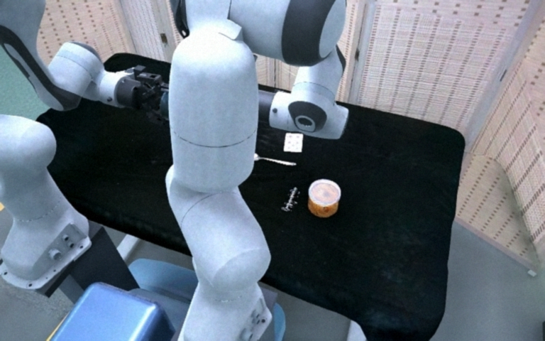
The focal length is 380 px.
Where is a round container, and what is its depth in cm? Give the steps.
Pixel: (311, 205)
Edge pixels: (308, 205), (336, 209)
Span in the image = sqrt((336 - 308)^2 + (209 - 205)^2) = 28 px
Physical span: about 7.9 cm
Depth = focal length * physical span / span in the image = 380 * 7.9 / 28 = 107.2 cm
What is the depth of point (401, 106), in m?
1.514
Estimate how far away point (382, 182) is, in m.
1.116
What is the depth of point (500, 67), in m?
1.325
